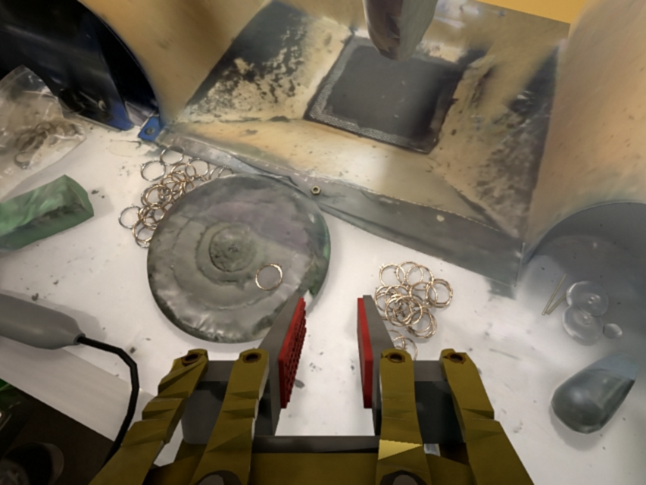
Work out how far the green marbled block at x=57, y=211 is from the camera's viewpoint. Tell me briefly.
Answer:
23.0 centimeters.
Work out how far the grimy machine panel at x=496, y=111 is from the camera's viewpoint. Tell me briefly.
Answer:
28.4 centimeters.
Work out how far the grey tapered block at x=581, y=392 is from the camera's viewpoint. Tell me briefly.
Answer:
15.9 centimeters.
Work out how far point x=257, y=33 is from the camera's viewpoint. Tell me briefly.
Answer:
32.2 centimeters.
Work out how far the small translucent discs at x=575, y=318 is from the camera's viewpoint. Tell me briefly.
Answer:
18.8 centimeters.
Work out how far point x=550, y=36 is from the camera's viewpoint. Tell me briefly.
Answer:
29.7 centimeters.
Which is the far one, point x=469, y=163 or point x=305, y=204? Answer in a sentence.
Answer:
Point x=469, y=163 is the farther one.
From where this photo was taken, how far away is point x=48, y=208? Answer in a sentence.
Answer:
I'd estimate 22.9 centimeters.
